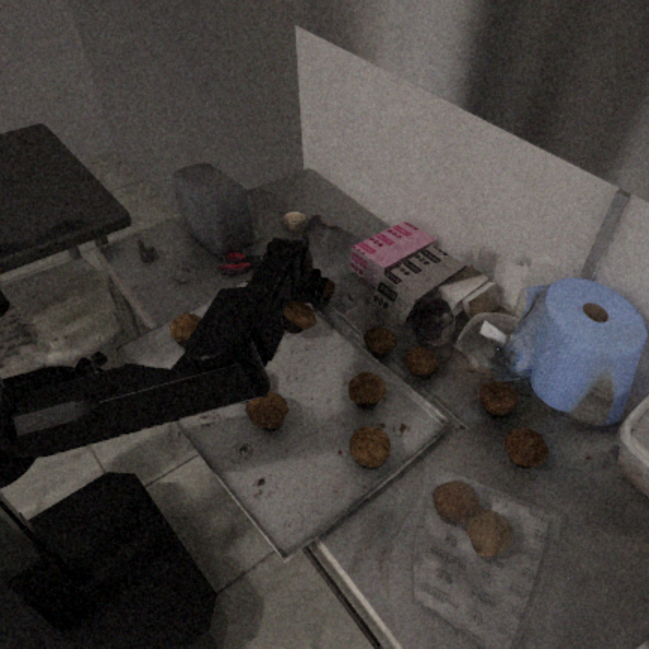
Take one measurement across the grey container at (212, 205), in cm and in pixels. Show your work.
Actual span ≈ 24.8 cm
Edge pixels: (202, 162), (224, 255)
Apparent span = √((224 − 202)² + (255 − 162)²) = 96 px
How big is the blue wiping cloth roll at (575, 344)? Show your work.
Actual span ≈ 27.0 cm
Edge pixels: (554, 411), (596, 282)
Apparent span = √((596 − 554)² + (411 − 282)²) = 136 px
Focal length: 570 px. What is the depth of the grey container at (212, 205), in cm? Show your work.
Distance = focal length × actual span ÷ apparent span = 570 × 24.8 ÷ 96 = 147.2 cm
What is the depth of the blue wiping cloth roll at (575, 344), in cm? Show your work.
Distance = focal length × actual span ÷ apparent span = 570 × 27.0 ÷ 136 = 113.2 cm
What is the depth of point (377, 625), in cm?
86.5
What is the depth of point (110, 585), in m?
1.535
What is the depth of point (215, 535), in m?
1.890
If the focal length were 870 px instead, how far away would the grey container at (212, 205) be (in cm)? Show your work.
Distance = focal length × actual span ÷ apparent span = 870 × 24.8 ÷ 96 = 224.8 cm
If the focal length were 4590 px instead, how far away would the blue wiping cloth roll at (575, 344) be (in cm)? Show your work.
Distance = focal length × actual span ÷ apparent span = 4590 × 27.0 ÷ 136 = 911.2 cm
